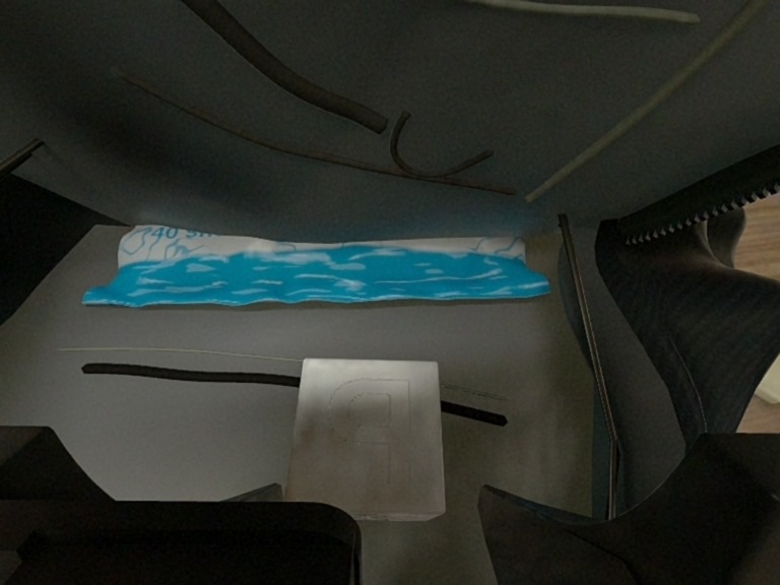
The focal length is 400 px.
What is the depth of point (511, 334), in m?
0.202
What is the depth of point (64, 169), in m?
0.168
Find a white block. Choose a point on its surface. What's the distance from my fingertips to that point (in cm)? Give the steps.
Where the fingertips would meet: at (381, 493), depth ≈ 15.0 cm
White block: at (393, 453), depth ≈ 13.6 cm
Ahead = object depth - fingertip depth = 13.6 - 15.0 = -1.4 cm
Right of the fingertips ≈ 0.5 cm
Down from the fingertips ≈ -2.1 cm
Distance = sqrt(ahead^2 + right^2 + down^2) = sqrt((-1.4)^2 + 0.5^2 + (-2.1)^2) = 2.6 cm
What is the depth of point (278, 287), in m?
0.199
